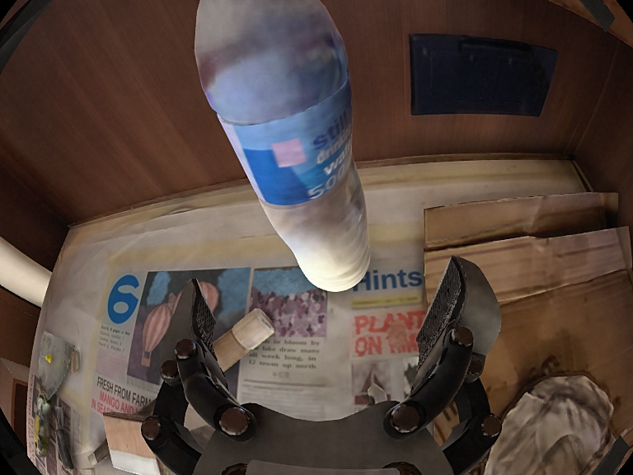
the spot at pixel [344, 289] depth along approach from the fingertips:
3.9 cm
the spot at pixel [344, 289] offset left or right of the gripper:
Right: 2.0 cm
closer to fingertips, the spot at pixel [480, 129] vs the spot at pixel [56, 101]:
The spot at pixel [480, 129]
